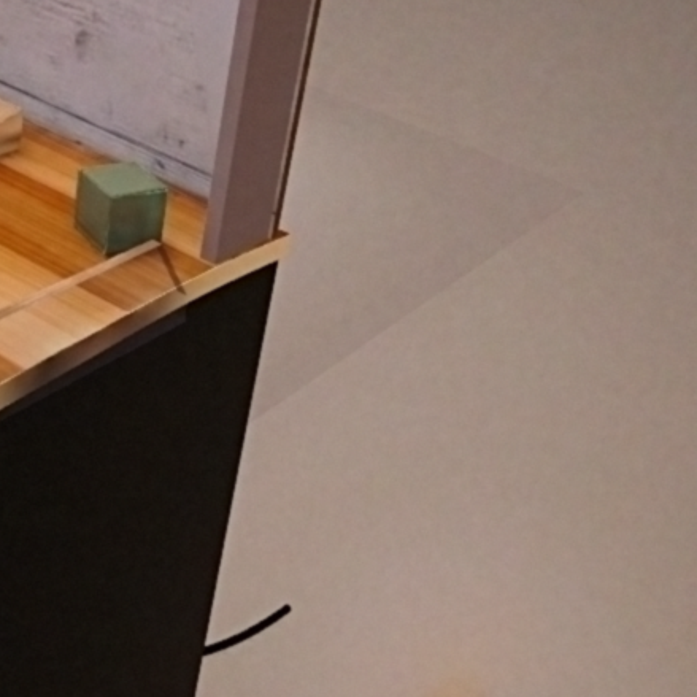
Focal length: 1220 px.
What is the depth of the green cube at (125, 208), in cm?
56.2
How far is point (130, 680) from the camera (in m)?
0.647
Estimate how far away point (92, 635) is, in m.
0.588
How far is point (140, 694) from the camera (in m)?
0.665
